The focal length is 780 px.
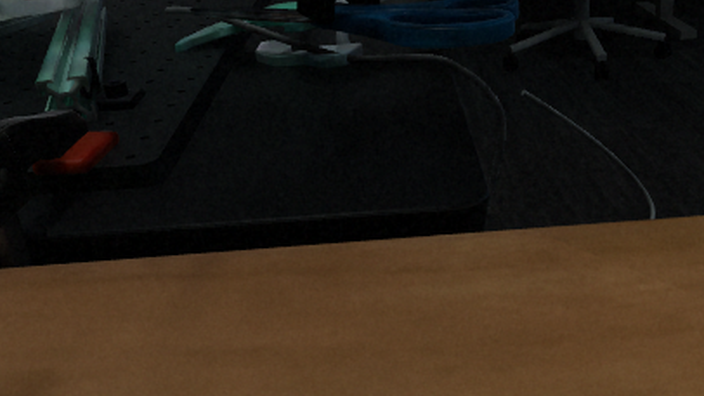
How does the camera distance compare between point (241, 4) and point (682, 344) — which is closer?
point (682, 344)

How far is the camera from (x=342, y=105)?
45.8 cm

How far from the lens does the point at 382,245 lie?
290mm

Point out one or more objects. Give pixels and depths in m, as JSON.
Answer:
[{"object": "blue handled scissors", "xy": [484, 9], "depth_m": 0.378}]

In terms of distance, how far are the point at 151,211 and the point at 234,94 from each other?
0.551 ft

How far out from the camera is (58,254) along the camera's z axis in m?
0.337

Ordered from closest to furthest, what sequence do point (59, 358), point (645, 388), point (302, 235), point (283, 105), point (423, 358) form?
point (645, 388) < point (423, 358) < point (59, 358) < point (302, 235) < point (283, 105)

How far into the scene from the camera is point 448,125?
410mm

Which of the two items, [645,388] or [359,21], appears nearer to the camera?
[645,388]

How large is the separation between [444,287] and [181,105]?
24.0cm

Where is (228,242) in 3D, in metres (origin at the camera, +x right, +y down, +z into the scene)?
(-0.052, 0.019, 0.331)

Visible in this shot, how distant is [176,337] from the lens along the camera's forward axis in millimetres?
248

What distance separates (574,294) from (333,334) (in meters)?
0.079

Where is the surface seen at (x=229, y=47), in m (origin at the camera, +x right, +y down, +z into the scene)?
(-0.086, -0.106, 0.567)

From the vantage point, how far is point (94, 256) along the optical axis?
337 millimetres

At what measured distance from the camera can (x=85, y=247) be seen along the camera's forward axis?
334 mm

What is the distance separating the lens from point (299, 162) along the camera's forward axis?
38.2 cm

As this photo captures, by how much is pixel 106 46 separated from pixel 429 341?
1.445ft
